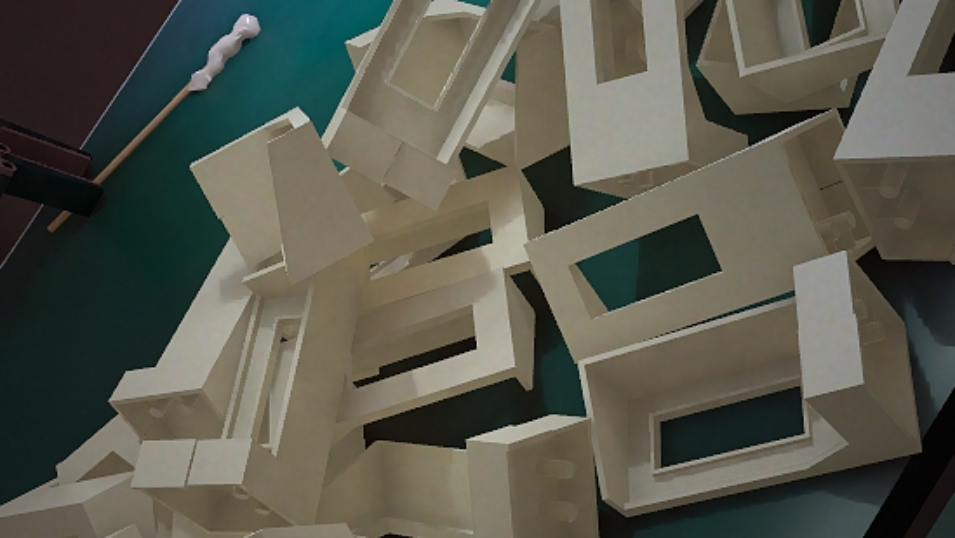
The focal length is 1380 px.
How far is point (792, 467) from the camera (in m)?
0.45
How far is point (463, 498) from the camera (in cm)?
52.2
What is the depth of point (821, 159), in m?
0.47
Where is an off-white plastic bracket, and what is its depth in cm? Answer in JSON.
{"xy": [875, 408], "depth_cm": 40.7}
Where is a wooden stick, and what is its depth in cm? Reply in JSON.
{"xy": [218, 51], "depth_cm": 78.8}
